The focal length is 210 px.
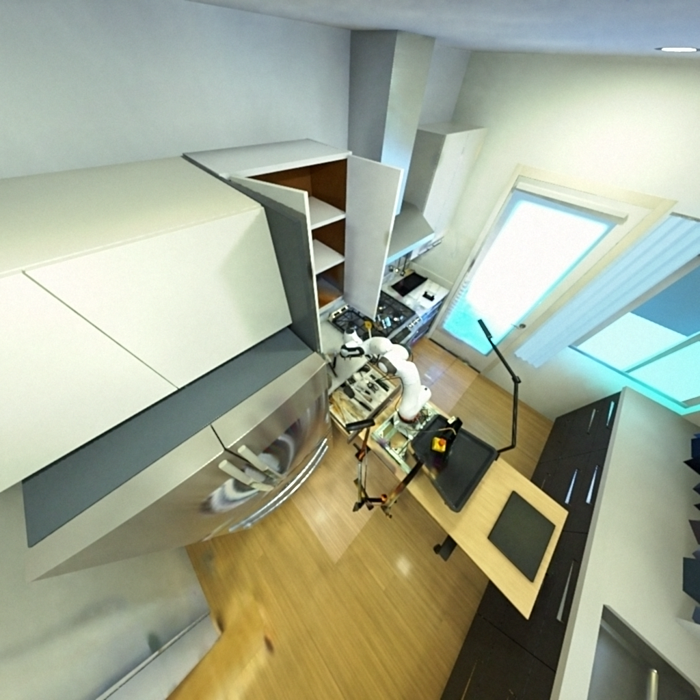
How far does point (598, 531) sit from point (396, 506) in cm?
136.5

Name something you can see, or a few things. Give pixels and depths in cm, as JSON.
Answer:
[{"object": "white drawer organizer", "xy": [378, 401], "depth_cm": 187.0}, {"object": "dark rectangular slab", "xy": [528, 550], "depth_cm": 116.3}, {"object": "cabinet door", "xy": [363, 273], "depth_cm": 134.0}]

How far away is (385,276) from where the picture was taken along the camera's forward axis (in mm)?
2569

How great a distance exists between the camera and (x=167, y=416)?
29.07 inches

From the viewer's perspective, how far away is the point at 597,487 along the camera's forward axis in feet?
4.88

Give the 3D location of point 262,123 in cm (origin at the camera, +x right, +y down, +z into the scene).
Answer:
(-39.4, -101.6, 95.2)

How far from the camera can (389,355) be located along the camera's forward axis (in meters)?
1.20

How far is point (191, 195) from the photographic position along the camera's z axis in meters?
0.61

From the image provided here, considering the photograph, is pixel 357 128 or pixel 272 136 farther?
pixel 357 128

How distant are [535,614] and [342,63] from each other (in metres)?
3.17

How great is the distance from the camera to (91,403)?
577 mm

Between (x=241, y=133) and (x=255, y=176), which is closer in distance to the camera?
(x=241, y=133)

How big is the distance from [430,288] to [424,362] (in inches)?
40.65

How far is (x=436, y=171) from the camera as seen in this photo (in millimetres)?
1517

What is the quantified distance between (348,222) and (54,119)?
1.02m

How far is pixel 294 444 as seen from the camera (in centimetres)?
115.3

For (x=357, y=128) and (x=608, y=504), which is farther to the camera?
(x=608, y=504)

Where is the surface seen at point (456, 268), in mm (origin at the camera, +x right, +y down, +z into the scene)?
(1218, -928, 2432)
